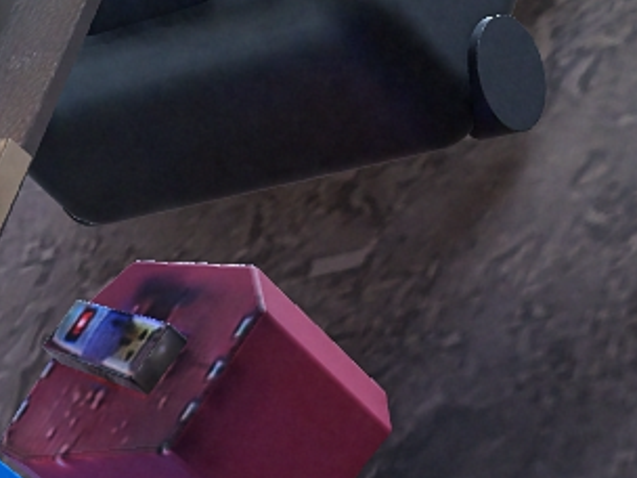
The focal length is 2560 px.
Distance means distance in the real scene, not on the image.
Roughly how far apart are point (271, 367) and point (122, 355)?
0.116 m

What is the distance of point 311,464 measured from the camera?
1.978 metres

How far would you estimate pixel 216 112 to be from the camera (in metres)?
2.171

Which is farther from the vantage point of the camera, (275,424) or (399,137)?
(399,137)

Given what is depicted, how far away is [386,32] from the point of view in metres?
2.054

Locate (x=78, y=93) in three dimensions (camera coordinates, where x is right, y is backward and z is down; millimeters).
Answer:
(-208, -2219, -126)

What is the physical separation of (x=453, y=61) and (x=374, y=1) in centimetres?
10.0

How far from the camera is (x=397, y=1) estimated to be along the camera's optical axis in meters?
2.056

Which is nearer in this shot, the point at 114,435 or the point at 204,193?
the point at 114,435

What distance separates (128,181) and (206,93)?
177mm

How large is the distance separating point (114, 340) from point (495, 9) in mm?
450

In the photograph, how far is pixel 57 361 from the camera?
205.1 cm

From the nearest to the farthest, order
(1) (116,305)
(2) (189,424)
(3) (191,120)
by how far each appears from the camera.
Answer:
(2) (189,424), (1) (116,305), (3) (191,120)

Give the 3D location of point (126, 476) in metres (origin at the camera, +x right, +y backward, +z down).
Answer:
(-0.147, -1.956, 0.182)

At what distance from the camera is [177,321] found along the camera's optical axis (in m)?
1.982

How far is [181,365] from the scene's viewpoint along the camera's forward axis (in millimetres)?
1945

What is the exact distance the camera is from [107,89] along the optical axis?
2.199 m
